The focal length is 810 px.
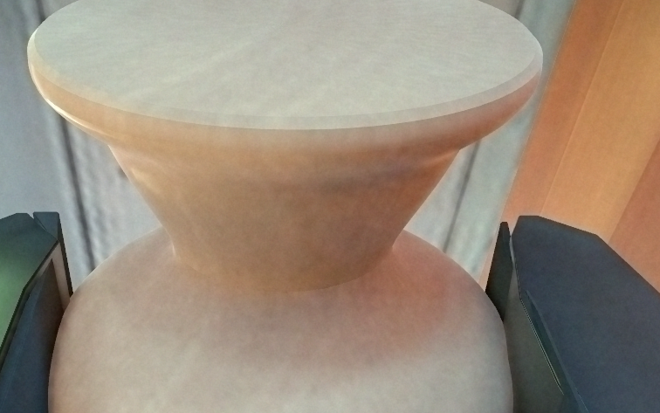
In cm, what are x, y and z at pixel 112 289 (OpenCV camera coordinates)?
(-2.1, 0.8, 7.7)

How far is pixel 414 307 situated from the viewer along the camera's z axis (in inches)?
2.94

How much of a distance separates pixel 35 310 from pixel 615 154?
0.130 m

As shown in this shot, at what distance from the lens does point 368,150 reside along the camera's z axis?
0.168 feet

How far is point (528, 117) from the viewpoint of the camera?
21.1cm

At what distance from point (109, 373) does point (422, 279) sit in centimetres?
3.0

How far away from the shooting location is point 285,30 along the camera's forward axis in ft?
0.217

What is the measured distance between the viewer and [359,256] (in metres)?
0.067

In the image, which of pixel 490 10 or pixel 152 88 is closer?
pixel 152 88

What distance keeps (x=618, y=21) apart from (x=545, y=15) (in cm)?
2.5

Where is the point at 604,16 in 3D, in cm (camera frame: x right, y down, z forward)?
(5.7, -4.0, 17.2)

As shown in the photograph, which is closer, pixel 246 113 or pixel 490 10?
pixel 246 113

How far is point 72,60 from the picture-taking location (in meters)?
0.058

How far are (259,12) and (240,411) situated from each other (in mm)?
34

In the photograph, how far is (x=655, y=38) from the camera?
152 mm

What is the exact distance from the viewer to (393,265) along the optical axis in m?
0.076
